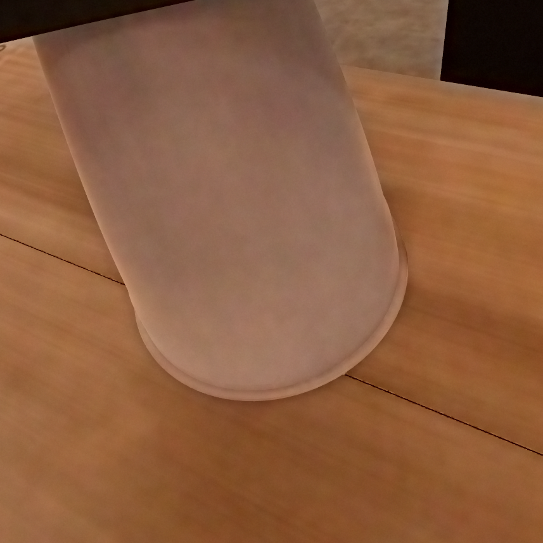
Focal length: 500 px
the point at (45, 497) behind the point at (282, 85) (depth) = 5.7 centimetres
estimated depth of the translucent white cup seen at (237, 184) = 10.8 centimetres
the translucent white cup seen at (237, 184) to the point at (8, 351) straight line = 13.9 centimetres
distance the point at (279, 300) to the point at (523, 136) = 13.9 centimetres
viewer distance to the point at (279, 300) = 13.4 centimetres
